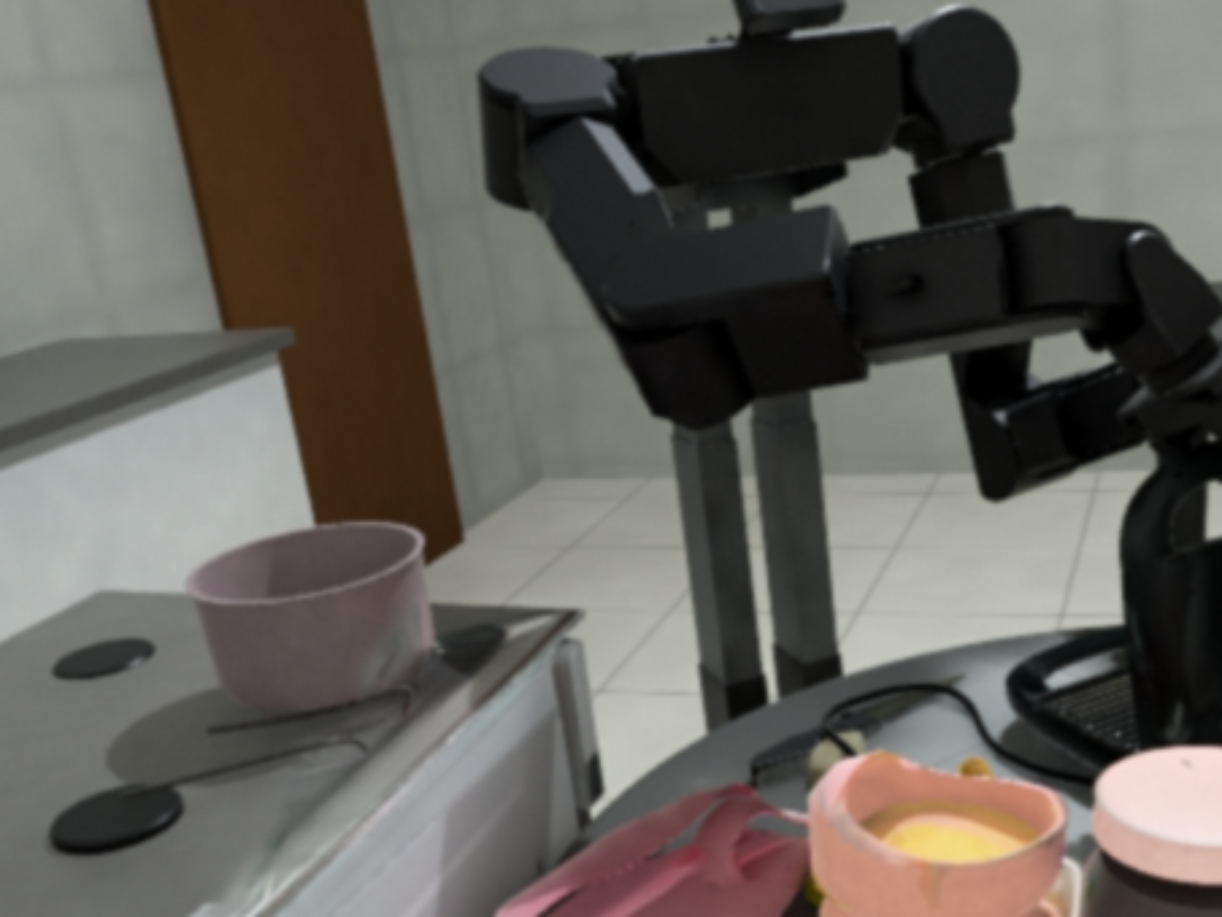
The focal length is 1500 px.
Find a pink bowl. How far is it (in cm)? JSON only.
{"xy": [907, 880], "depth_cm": 69.2}
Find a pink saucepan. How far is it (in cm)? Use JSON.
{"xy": [285, 612], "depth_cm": 94.9}
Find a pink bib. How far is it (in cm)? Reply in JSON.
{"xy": [658, 899], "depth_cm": 99.5}
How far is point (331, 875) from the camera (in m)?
0.868
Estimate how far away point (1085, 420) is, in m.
1.387
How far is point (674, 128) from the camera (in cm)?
132.0
